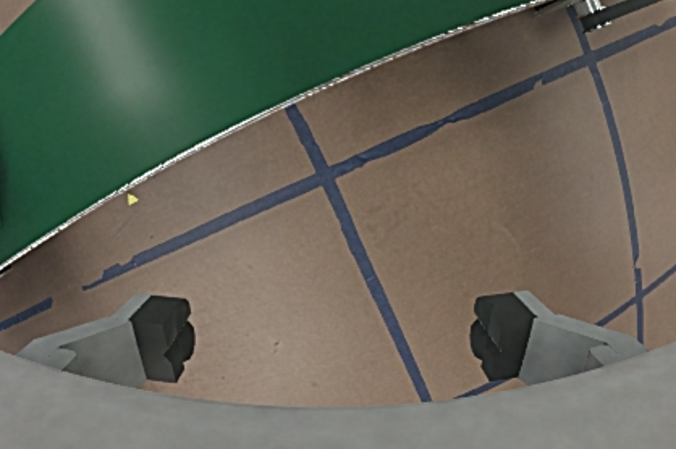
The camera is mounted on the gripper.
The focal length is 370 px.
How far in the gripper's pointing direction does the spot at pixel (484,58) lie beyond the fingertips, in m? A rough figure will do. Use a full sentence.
Measured along the approach axis, the fingertips are short of the spot at pixel (484,58) by 0.17 m.
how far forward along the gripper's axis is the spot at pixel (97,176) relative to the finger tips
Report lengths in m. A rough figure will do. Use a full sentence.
The gripper's remaining advance to be level with the spot at pixel (97,176) is 0.10 m.
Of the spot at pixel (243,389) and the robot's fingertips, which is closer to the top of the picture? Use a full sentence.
The robot's fingertips are nearer the top of the picture than the spot at pixel (243,389).
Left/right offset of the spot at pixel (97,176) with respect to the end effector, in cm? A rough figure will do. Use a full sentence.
Centering the tool tip on the spot at pixel (97,176) calls for a sideways translation of 14 cm to the left.
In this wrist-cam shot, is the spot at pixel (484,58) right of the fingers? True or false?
True
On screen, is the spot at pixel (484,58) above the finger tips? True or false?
True.
